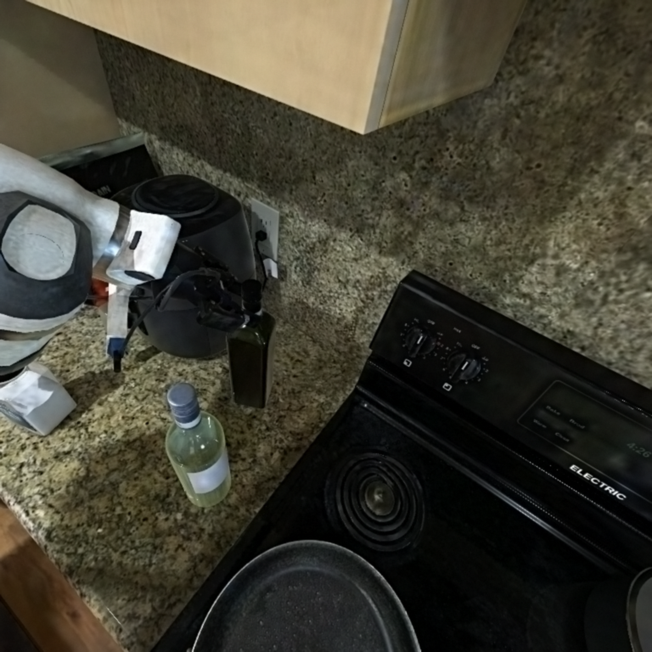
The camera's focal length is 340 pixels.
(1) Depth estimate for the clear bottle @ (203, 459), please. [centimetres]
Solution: Roughly 43.3 cm
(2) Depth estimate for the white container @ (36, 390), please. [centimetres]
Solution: Roughly 55.2 cm
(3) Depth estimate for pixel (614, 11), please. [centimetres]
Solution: Roughly 30.7 cm
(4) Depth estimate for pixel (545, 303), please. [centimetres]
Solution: Roughly 48.3 cm
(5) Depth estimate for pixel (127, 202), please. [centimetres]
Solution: Roughly 59.0 cm
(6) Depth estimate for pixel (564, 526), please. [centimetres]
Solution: Roughly 58.1 cm
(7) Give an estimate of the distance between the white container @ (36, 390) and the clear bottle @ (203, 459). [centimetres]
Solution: Roughly 34.6 cm
